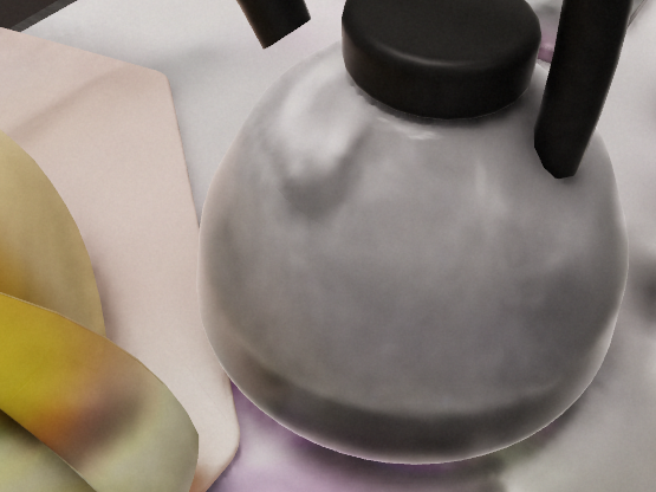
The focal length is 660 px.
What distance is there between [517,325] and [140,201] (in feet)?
0.496

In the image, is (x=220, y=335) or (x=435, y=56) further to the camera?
(x=220, y=335)

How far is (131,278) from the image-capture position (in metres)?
0.216

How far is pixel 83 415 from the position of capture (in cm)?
12.1

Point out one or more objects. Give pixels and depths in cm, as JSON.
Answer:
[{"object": "grey kettle", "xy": [468, 286], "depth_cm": 13.3}]

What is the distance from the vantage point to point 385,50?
0.129 m

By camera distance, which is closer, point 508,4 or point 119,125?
point 508,4

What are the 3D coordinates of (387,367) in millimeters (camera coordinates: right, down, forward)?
(13, 26, 140)

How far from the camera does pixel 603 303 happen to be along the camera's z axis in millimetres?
151

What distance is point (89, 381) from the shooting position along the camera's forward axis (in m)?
0.124

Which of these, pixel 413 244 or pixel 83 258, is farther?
pixel 83 258

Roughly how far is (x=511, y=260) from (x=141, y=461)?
0.084 m

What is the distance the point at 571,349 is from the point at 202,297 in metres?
0.094

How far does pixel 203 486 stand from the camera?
0.170 m

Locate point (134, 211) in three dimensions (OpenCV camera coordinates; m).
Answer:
(-0.068, -0.012, 0.237)

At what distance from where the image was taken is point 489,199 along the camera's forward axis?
133mm

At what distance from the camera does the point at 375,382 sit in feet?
0.465

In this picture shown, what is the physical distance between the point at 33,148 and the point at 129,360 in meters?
0.157
